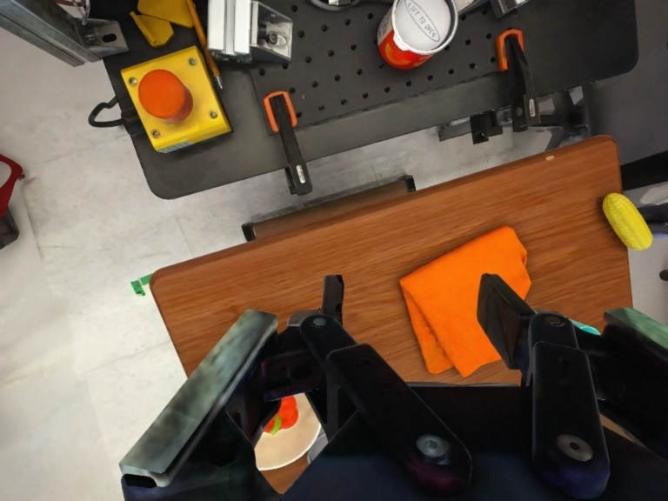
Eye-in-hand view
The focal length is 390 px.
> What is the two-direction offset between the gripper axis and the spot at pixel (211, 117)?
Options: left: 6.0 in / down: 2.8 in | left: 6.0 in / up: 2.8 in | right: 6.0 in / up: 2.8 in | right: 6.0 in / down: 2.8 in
left: 6.0 in / up: 2.8 in
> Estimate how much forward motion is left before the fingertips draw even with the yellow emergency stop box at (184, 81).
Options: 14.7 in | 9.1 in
9.1 in
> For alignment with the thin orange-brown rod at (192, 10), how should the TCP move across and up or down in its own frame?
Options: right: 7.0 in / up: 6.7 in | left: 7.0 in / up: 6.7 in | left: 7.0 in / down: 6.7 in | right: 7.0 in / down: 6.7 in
left: 7.0 in / up: 6.7 in
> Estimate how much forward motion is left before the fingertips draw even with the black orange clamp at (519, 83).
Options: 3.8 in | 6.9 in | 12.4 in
12.4 in
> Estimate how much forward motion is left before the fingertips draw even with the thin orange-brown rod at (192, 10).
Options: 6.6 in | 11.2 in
11.2 in
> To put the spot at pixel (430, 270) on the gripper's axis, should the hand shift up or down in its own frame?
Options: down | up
down
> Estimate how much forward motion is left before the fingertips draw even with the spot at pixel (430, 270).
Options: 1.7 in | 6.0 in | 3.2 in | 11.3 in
11.3 in
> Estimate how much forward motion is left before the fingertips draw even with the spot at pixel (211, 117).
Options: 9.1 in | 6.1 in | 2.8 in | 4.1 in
9.1 in
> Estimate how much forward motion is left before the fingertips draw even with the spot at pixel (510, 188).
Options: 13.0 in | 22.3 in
13.0 in
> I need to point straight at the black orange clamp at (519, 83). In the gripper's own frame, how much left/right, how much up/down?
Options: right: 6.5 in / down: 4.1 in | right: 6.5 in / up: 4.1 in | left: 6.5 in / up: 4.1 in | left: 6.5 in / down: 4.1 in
right: 6.5 in / up: 4.1 in
